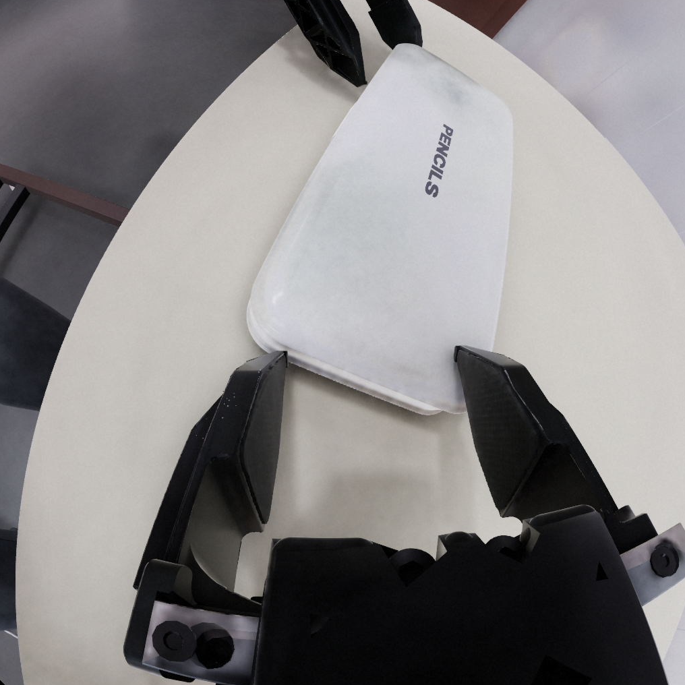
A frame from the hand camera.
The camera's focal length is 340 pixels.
So how far away from us is pixel (363, 163) in this picture? No need to be exact. Tell me briefly. Answer: 11 cm, roughly.
Tell me if pixel (73, 543) is beyond 3 cm from the camera. Write 1 for yes and 0 for no. Answer: 1
From where the camera is, is pixel (458, 150) the more distant one compared to pixel (133, 215)? Write 1 for yes and 0 for no. Answer: 1
Figure out whether pixel (280, 266) or the white box @ (425, 134) is nearer the camera. Answer in a sentence. Answer: I'd say pixel (280, 266).
What's the distance between pixel (73, 543) and the white box @ (425, 134)? No need to be exact. Tell me briefly. Answer: Around 21 cm, point to point.
Tell me the distance from the viewpoint to pixel (69, 108). No need to be exact. Tell me briefly. Answer: 75 cm, roughly.
Quick sanity check: pixel (369, 171) more than 5 cm out from the camera? Write 1 for yes and 0 for no. Answer: 1
